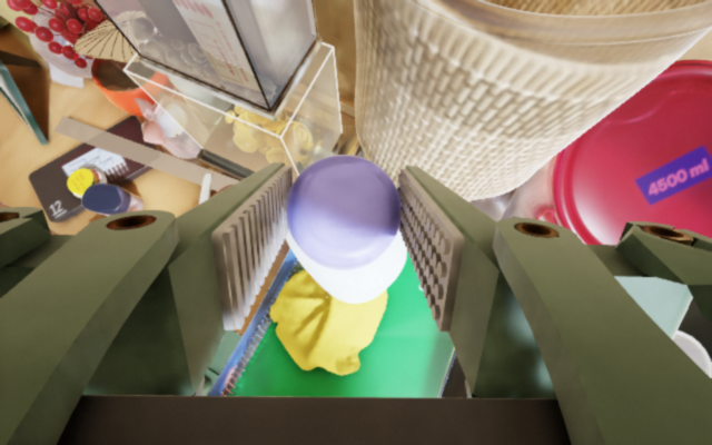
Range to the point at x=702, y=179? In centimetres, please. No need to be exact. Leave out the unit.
24
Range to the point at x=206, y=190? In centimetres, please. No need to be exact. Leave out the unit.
49
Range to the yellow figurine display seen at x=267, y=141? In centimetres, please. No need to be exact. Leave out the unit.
34
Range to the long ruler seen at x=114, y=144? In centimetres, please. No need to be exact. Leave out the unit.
51
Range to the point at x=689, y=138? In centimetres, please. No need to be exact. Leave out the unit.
23
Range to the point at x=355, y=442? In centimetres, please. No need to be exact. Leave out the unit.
2
